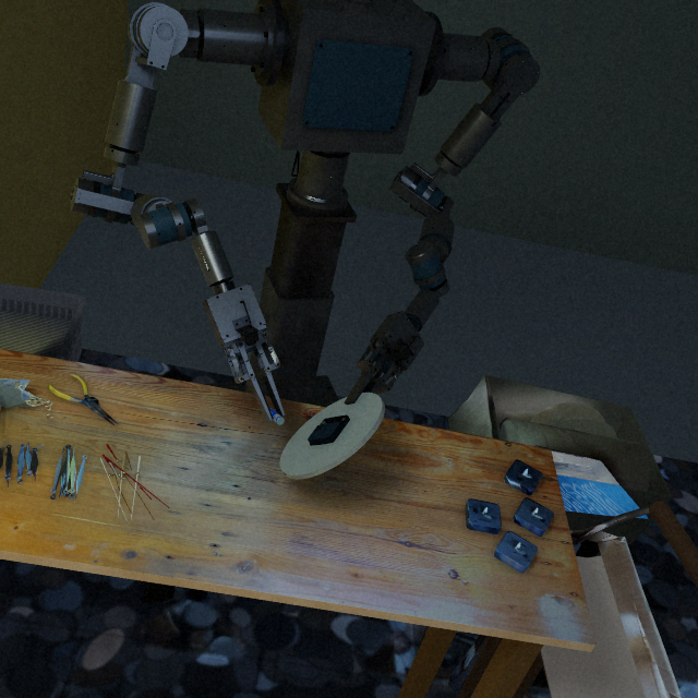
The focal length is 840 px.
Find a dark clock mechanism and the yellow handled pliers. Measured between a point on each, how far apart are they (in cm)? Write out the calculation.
Dark clock mechanism: at (531, 510), depth: about 153.7 cm
Yellow handled pliers: at (89, 400), depth: about 153.8 cm
Offset in the image plane: about 83.2 cm
Depth offset = 153.8 - 153.7 = 0.1 cm
Total distance = sqrt(offset in the image plane^2 + depth offset^2) = sqrt(83.2^2 + 0.1^2) = 83.2 cm
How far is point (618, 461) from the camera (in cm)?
194.0
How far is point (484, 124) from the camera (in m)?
1.801
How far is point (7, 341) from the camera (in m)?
2.084
